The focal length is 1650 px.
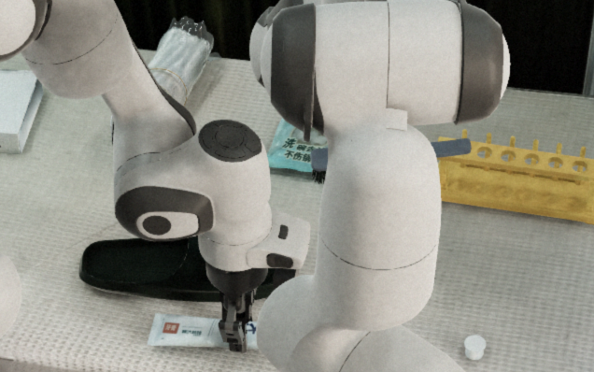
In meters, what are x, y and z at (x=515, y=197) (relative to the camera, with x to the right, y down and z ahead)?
(0.298, 0.016, 2.256)

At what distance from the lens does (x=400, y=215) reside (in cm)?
141.9

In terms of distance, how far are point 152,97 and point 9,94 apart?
21.70 inches

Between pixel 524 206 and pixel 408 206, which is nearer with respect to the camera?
pixel 408 206

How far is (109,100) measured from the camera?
1.885 m

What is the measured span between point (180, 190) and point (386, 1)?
1.465 feet

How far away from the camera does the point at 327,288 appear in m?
1.505

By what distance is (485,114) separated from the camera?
1456 mm

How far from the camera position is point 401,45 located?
1.421m

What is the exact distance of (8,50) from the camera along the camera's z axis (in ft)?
5.083

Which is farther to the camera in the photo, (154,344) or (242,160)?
(154,344)

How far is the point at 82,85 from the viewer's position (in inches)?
66.97

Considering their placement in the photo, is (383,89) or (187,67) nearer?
(383,89)

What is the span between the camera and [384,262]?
4.752ft

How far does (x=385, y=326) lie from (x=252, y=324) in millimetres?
585

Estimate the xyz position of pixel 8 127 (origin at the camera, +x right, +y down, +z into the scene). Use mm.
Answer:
(-407, -82, 2338)

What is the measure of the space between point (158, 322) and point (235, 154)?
37.1 cm

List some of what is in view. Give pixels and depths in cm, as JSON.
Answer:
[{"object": "white toothpaste tube", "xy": [166, 329], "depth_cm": 209.9}, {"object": "yellow test tube rack", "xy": [543, 191], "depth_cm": 226.4}]
